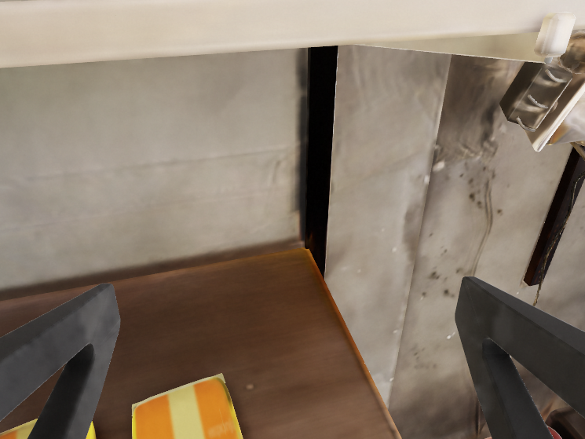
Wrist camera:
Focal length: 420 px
1. can u tell if the grey shelf at (x=31, y=16) is left or right of gripper
Tell me briefly.
Left, as far as I can tell.
2. Point (x=262, y=343) sideways from the fingers: how far? Tell me briefly.
Should be 2.5cm to the left.
3. Which side of the fingers is point (x=177, y=411) on, and how far over? Tell me briefly.
8.9cm to the left, roughly.
4. With 8cm more along my pointing direction, would I still be short of point (x=177, y=411)?
yes
5. distance from camera to the grey shelf at (x=31, y=16)? Tell me briefly.
Somewhere near 9.7cm.
6. From the wrist camera's point of view, how high or low is point (x=177, y=411) relative to the gripper's aim? Tell me briefly.
Target offset 24.5cm down.
7. Moving forward 10cm along where it's aimed, does the hand stay short of point (x=262, y=343)?
yes
